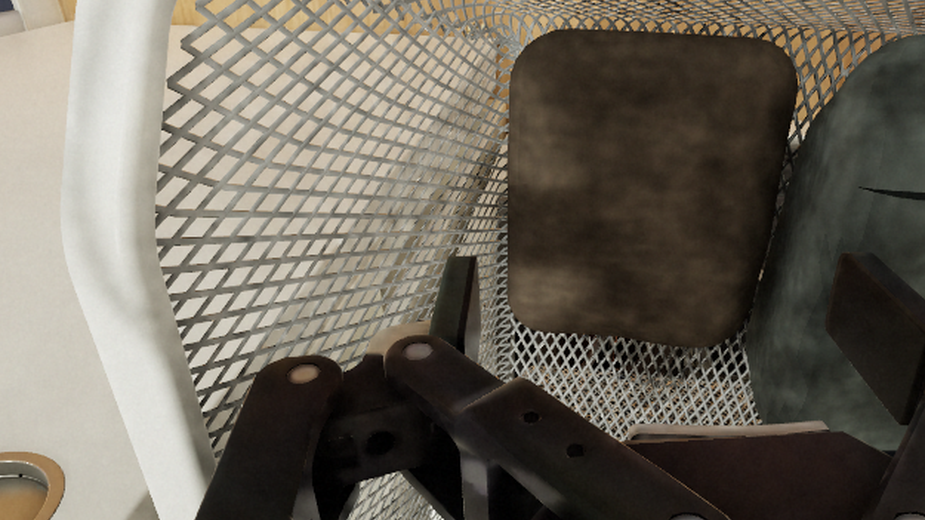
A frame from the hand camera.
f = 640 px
Q: Wrist camera view: which way, up or down, to aim the gripper at the brown folded cloth at <696, 184>?
A: up
Q: Wrist camera view: which way, up or down, to aim the gripper at the spot at <574, 279>?
A: down
Q: Wrist camera view: which way, up or down, to aim the gripper at the spot at <691, 79>?
A: up
Q: Relative to my gripper, is the spot at <574, 279> on the left or the right?
A: left
Q: For alignment with the brown folded cloth at <696, 184>, what lateral step should the arm take in metres?
A: 0.02 right
Q: Is the spot at <691, 79> on the gripper's right or left side?
A: right
